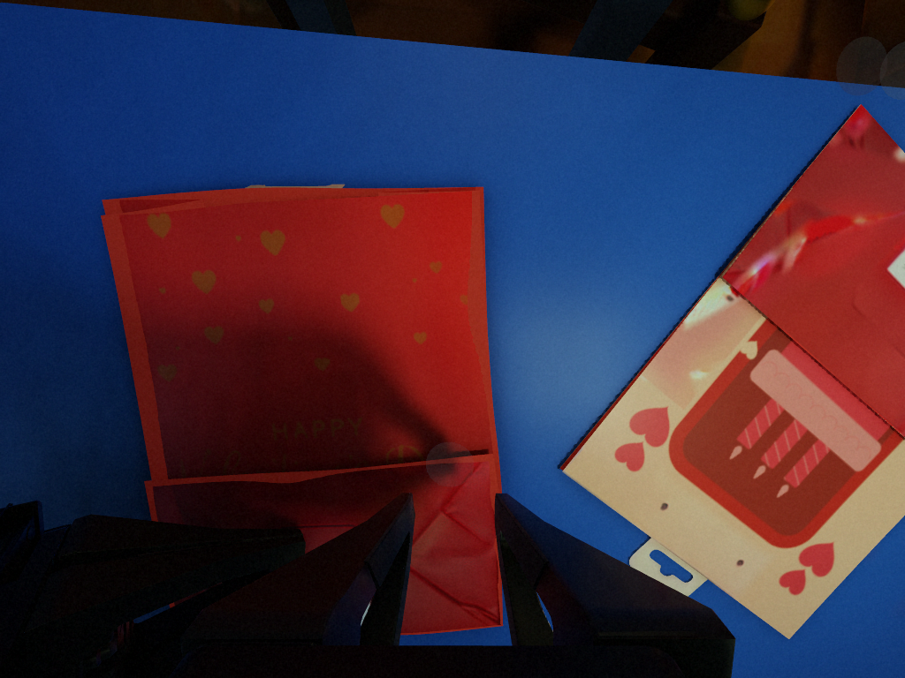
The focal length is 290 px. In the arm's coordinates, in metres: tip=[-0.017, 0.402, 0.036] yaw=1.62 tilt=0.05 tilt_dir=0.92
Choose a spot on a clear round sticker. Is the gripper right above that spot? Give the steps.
Clear round sticker: at (461, 454)
Spot straight below the gripper: (452, 471)
Offset right in the image ≈ 0.004 m
Offset up in the image ≈ 0.009 m
Image right, in the arm's axes = (cos(yaw), sin(yaw)) = (cos(1.62), sin(1.62)) = (-0.049, 0.999)
Image up, in the arm's axes = (-sin(yaw), cos(yaw)) = (-0.999, -0.049)
Move = offset right × image right + offset up × image up = 0.004 × (-0.049, 0.999) + 0.009 × (-0.999, -0.049) = (-0.009, 0.004) m
Goal = tip + move = (-0.017, 0.402) + (-0.009, 0.004) = (-0.026, 0.406) m
Length of the move = √((-0.009)² + 0.004²) = 0.010 m
Lined up (within 0.02 m)? 0.010 < 0.02, so yes
